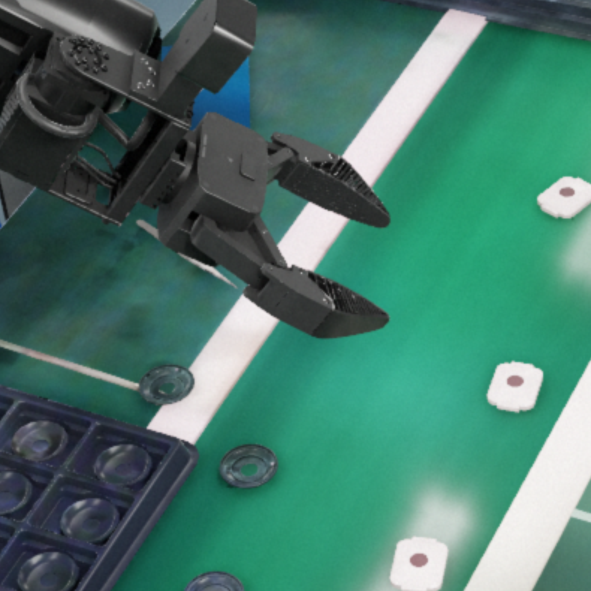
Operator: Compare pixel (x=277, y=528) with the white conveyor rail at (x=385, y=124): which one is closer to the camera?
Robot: Closer: pixel (x=277, y=528)
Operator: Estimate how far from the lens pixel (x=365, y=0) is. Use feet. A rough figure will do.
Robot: Roughly 7 feet from the viewpoint.
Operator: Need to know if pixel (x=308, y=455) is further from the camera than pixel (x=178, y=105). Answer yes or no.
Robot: yes
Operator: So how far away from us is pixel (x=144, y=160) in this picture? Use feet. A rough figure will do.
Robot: I'd estimate 4 feet.
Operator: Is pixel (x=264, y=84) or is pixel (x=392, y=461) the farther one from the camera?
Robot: pixel (x=264, y=84)
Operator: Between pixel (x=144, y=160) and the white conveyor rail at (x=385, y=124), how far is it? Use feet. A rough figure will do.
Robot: Approximately 2 feet.
